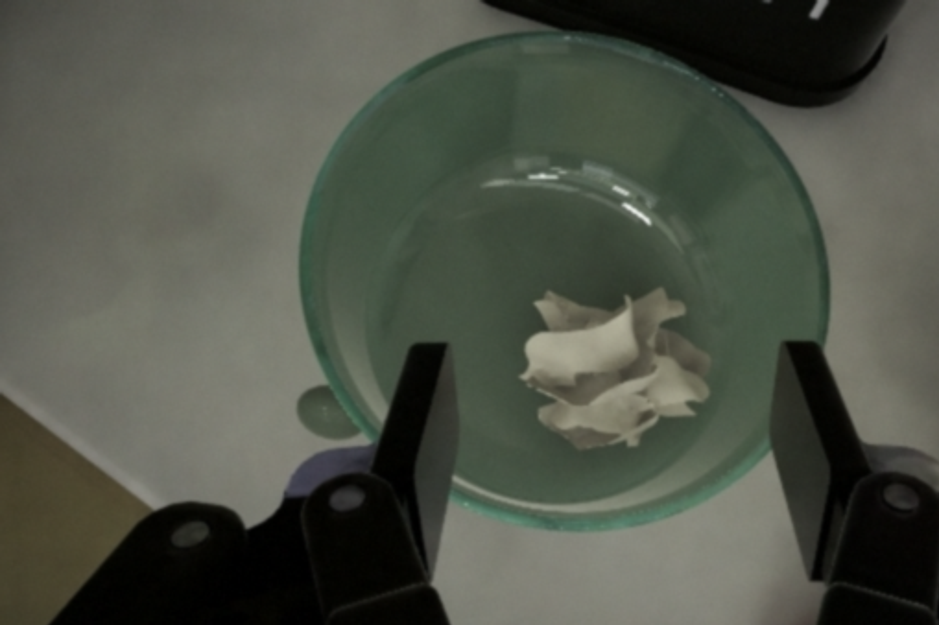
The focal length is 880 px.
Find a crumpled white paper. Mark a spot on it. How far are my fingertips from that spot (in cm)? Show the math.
Where the fingertips would meet: at (613, 370), depth ≈ 16.2 cm
Crumpled white paper: at (600, 349), depth ≈ 24.8 cm
Forward = object depth - fingertip depth = 24.8 - 16.2 = 8.6 cm
Right of the fingertips ≈ -0.1 cm
Down from the fingertips ≈ -0.2 cm
Distance = sqrt(forward^2 + right^2 + down^2) = sqrt(8.6^2 + (-0.1)^2 + (-0.2)^2) = 8.6 cm
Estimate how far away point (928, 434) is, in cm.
31.8
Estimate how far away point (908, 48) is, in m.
0.373
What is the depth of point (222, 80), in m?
0.319
